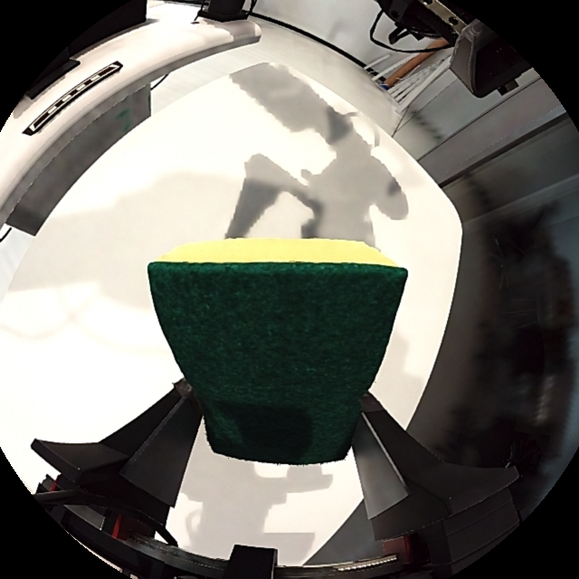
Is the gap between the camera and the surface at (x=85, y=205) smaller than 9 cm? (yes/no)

No

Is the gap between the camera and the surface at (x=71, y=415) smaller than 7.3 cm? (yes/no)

No

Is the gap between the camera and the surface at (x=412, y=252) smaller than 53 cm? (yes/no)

Yes

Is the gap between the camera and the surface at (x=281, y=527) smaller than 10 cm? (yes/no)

No

